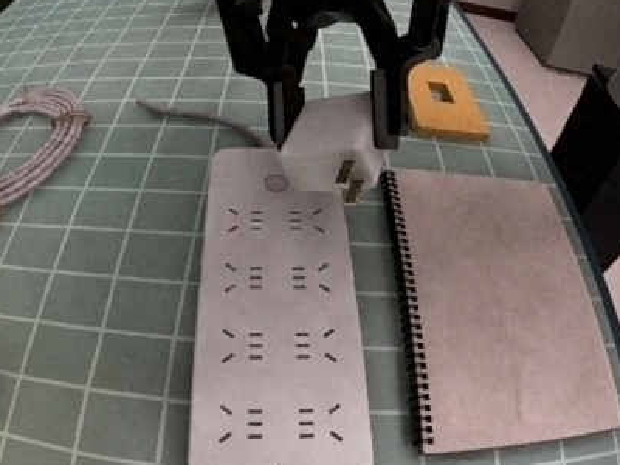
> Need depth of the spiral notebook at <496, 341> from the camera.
approx. 26.2 centimeters
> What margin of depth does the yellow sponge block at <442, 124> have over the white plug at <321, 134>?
approx. 17.5 centimeters
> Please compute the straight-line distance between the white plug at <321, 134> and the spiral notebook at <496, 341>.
approx. 16.7 centimeters
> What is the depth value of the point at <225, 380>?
approx. 21.6 centimeters
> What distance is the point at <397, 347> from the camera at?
approx. 26.6 centimeters
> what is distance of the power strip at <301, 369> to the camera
approx. 22.4 centimeters
